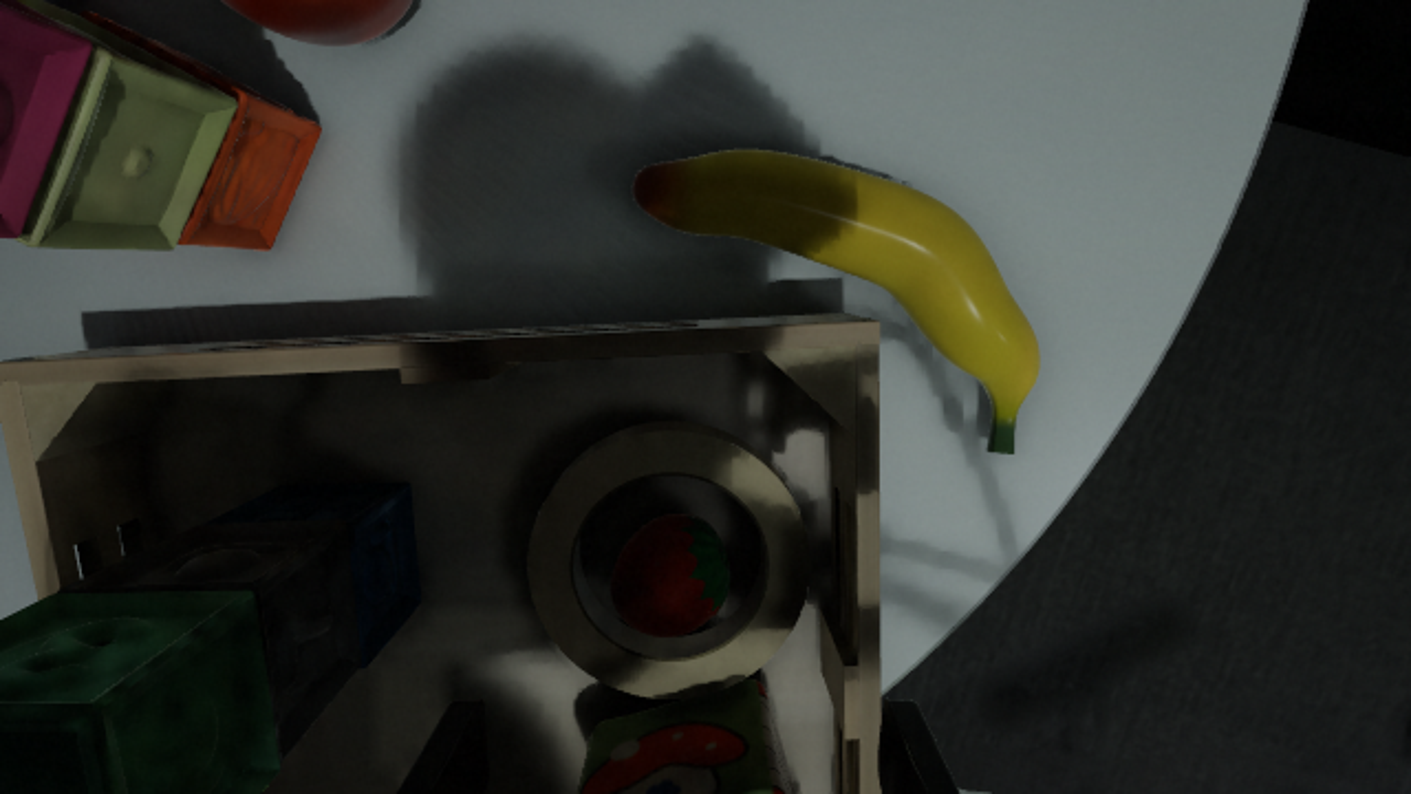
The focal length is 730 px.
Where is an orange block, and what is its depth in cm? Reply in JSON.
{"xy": [248, 190], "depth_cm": 25.5}
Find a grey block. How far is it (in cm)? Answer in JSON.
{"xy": [316, 592], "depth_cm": 23.2}
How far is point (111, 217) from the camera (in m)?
0.206
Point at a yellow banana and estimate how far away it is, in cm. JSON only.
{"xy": [880, 252], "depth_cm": 25.8}
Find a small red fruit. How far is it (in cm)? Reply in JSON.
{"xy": [658, 570], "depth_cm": 26.7}
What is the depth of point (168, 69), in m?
0.221
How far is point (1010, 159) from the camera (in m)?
0.290
